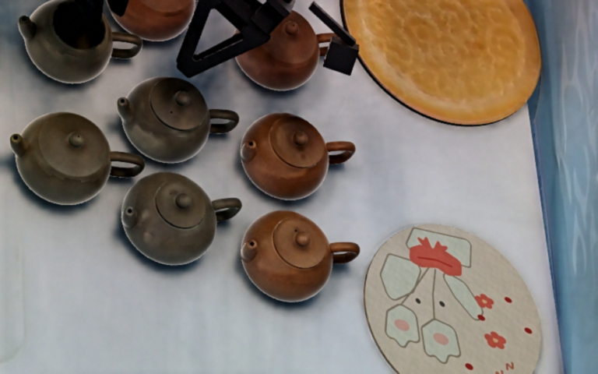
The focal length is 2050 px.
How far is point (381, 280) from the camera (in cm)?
180.7
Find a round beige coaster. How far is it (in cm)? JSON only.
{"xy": [444, 291], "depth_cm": 182.9}
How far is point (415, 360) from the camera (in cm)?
178.1
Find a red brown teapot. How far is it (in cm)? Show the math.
Location: (295, 284)
Edge pixels: (244, 233), (328, 278)
Apparent span = sqrt((328 - 244)**2 + (278 - 233)**2) = 95 px
True span ~ 8.1 cm
Distance = focal length * true span / apparent span = 2050 * 8.1 / 95 = 174.8 cm
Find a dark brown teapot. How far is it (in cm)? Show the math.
Location: (197, 240)
Edge pixels: (123, 199), (213, 237)
Apparent span = sqrt((213 - 123)**2 + (237 - 199)**2) = 98 px
True span ~ 8.2 cm
Distance = focal length * true span / apparent span = 2050 * 8.2 / 98 = 171.5 cm
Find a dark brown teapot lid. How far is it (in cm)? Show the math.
Location: (187, 202)
Edge pixels: (161, 185), (199, 223)
Apparent span = sqrt((199 - 161)**2 + (223 - 185)**2) = 54 px
True span ~ 4.5 cm
Distance = focal length * true span / apparent span = 2050 * 4.5 / 54 = 170.8 cm
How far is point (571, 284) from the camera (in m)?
1.854
